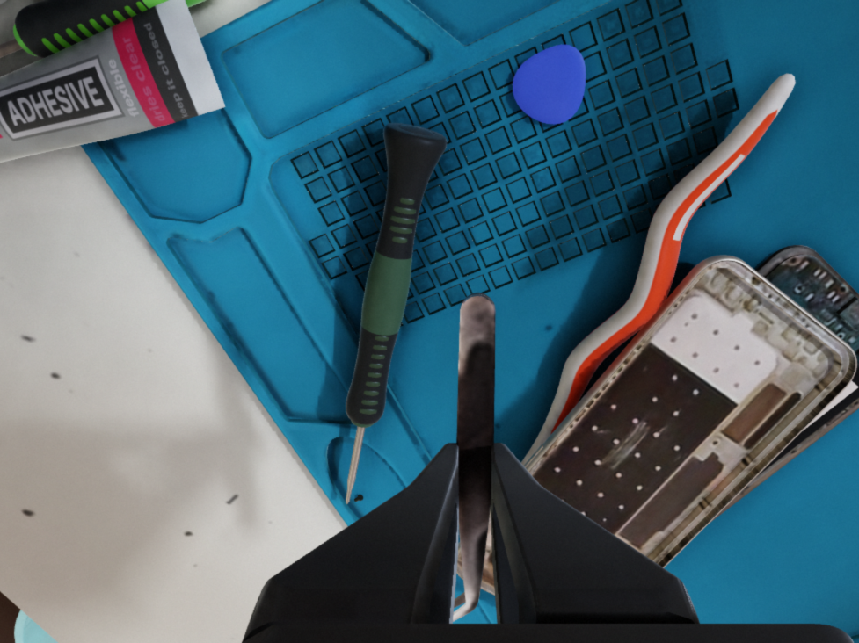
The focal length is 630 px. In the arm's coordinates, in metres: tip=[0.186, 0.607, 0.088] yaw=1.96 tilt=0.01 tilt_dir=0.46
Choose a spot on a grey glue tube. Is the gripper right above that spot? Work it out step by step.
Grey glue tube: pixel (51, 106)
Spot straight below the gripper: (475, 337)
Offset right in the image ~ -0.112 m
Offset up in the image ~ 0.076 m
Image right, in the arm's axes = (cos(yaw), sin(yaw)) = (cos(1.96), sin(1.96)) = (-0.379, 0.925)
Image up, in the arm's axes = (-sin(yaw), cos(yaw)) = (-0.925, -0.379)
Move = offset right * image right + offset up * image up = -0.112 * (-0.379, 0.925) + 0.076 * (-0.925, -0.379) = (-0.028, -0.132) m
Target = tip + move = (0.186, 0.607) + (-0.028, -0.132) = (0.158, 0.475) m
Length of the move = sqrt((-0.028)**2 + (-0.132)**2) = 0.135 m
Lined up (within 0.02 m)? 0.135 >= 0.02, so no
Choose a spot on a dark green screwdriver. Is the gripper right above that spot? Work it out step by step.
Dark green screwdriver: pixel (418, 147)
Spot straight below the gripper: (475, 337)
Offset right in the image ~ -0.014 m
Offset up in the image ~ 0.065 m
Image right, in the arm's axes = (cos(yaw), sin(yaw)) = (cos(1.96), sin(1.96)) = (-0.379, 0.925)
Image up, in the arm's axes = (-sin(yaw), cos(yaw)) = (-0.925, -0.379)
Move = offset right * image right + offset up * image up = -0.014 * (-0.379, 0.925) + 0.065 * (-0.925, -0.379) = (-0.055, -0.038) m
Target = tip + move = (0.186, 0.607) + (-0.055, -0.038) = (0.131, 0.569) m
Length of the move = sqrt((-0.055)**2 + (-0.038)**2) = 0.067 m
Lined up (within 0.02 m)? 0.067 >= 0.02, so no
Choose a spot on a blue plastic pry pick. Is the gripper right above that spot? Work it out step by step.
Blue plastic pry pick: pixel (550, 83)
Spot straight below the gripper: (475, 337)
Offset right in the image ~ 0.022 m
Offset up in the image ~ 0.081 m
Image right, in the arm's axes = (cos(yaw), sin(yaw)) = (cos(1.96), sin(1.96)) = (-0.379, 0.925)
Image up, in the arm's axes = (-sin(yaw), cos(yaw)) = (-0.925, -0.379)
Move = offset right * image right + offset up * image up = 0.022 * (-0.379, 0.925) + 0.081 * (-0.925, -0.379) = (-0.083, -0.010) m
Target = tip + move = (0.186, 0.607) + (-0.083, -0.010) = (0.103, 0.597) m
Length of the move = sqrt((-0.083)**2 + (-0.010)**2) = 0.084 m
Lined up (within 0.02 m)? 0.084 >= 0.02, so no
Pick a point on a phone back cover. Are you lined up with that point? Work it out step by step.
Phone back cover: pixel (674, 438)
Spot straight below the gripper: (475, 337)
Offset right in the image ~ 0.069 m
Offset up in the image ~ -0.034 m
Image right, in the arm's axes = (cos(yaw), sin(yaw)) = (cos(1.96), sin(1.96)) = (-0.379, 0.925)
Image up, in the arm's axes = (-sin(yaw), cos(yaw)) = (-0.925, -0.379)
Move = offset right * image right + offset up * image up = 0.069 * (-0.379, 0.925) + (-0.034) * (-0.925, -0.379) = (0.005, 0.077) m
Target = tip + move = (0.186, 0.607) + (0.005, 0.077) = (0.191, 0.684) m
Length of the move = sqrt(0.005**2 + 0.077**2) = 0.077 m
Lined up (within 0.02 m)? 0.077 >= 0.02, so no
